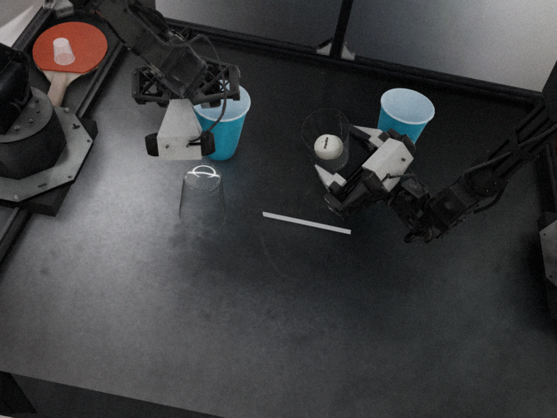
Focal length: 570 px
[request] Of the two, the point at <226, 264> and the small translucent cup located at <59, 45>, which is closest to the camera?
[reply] point at <226, 264>
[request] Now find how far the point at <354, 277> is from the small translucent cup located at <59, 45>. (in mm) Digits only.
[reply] 669
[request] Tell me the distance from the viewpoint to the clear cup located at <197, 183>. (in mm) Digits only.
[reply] 827
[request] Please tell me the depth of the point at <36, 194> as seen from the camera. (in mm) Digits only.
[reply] 841
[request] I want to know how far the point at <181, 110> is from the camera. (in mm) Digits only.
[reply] 755
